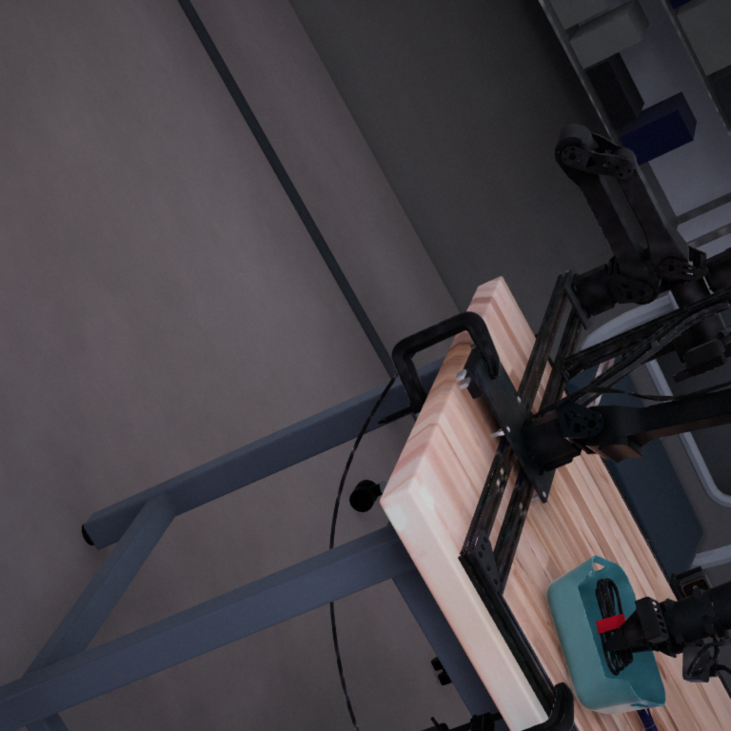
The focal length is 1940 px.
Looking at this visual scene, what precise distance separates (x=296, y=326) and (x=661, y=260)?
4.469 ft

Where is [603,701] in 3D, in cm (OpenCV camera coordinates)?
(30.6, 43.2, 249.6)

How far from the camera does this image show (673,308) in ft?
14.256

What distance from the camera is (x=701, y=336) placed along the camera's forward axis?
320.1 centimetres

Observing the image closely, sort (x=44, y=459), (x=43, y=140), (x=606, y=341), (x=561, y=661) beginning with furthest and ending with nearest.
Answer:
1. (x=43, y=140)
2. (x=44, y=459)
3. (x=606, y=341)
4. (x=561, y=661)

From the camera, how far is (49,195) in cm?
358.3

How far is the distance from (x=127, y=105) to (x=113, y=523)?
1176 millimetres

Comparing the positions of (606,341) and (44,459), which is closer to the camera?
(606,341)

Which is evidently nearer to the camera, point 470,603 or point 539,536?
point 470,603

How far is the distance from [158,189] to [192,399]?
0.501 meters

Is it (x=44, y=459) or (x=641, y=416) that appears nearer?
(x=641, y=416)

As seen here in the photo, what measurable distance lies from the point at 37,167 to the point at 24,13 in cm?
38.3

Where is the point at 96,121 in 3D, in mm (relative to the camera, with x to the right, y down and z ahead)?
(-537, -488, 3884)

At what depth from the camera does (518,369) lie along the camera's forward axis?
2.866m

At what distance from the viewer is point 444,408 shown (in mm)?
2517

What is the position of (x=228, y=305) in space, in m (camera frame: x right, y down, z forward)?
(-0.288, -0.127, 4.094)

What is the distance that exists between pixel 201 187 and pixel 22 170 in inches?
28.77

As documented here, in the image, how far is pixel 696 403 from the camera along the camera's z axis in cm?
256.9

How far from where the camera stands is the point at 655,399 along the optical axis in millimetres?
2590

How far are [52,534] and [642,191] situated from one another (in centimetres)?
109.9

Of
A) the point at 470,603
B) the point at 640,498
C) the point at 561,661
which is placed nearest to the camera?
the point at 470,603

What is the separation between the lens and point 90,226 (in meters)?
3.682

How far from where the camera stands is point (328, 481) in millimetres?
4187
